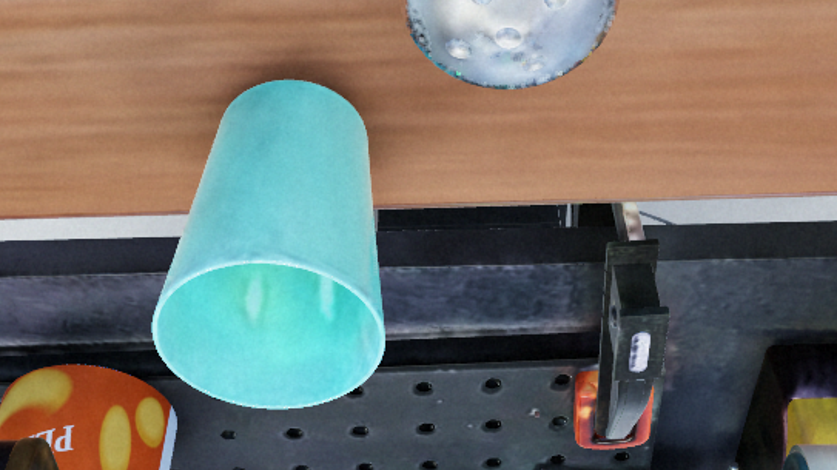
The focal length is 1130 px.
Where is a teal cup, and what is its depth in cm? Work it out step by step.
Pixel: (244, 310)
Edges: (243, 404), (348, 103)
Size in pixels = sqrt((348 - 243)**2 + (404 - 103)**2) = 319 px
Real size ~ 7.5 cm
Depth = focal length * real size / size in pixels = 1130 * 7.5 / 319 = 26.6 cm
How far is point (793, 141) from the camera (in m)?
0.289
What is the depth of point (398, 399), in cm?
41.8
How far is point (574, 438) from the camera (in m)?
0.436
